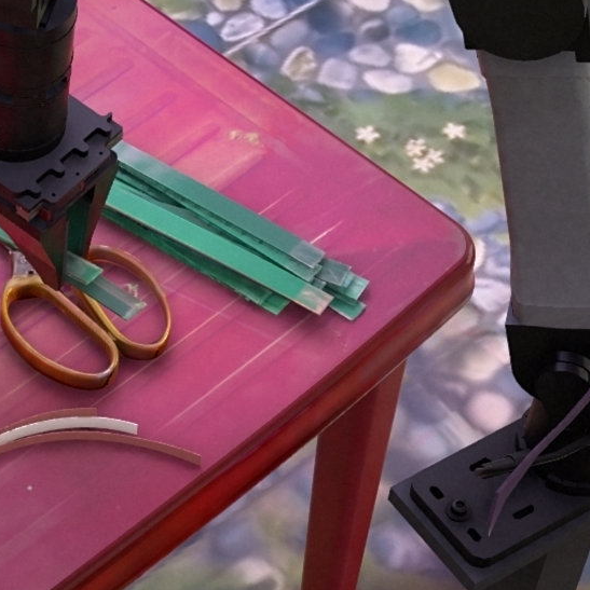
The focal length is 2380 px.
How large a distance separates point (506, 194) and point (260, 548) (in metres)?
0.805

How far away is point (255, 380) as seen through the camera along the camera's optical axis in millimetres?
1446

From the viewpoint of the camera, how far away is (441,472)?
1.383m

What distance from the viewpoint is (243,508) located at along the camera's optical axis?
2009 mm

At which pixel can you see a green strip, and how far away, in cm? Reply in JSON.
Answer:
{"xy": [241, 266], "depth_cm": 148.4}

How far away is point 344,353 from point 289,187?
5.61 inches

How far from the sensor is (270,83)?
7.753 feet

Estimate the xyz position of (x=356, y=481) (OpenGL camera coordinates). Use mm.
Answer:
(44, -132, -1685)

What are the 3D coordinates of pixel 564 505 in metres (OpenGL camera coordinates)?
(0.156, -0.122, -1.377)

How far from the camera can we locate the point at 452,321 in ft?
7.127

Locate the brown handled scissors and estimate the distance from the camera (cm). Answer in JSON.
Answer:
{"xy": [25, 274], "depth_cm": 146.9}

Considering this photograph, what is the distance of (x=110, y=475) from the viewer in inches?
54.56

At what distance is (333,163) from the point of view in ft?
5.160

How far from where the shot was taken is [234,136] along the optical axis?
1582 millimetres

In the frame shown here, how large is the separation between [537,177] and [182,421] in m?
0.309

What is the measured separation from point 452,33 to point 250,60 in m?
0.215
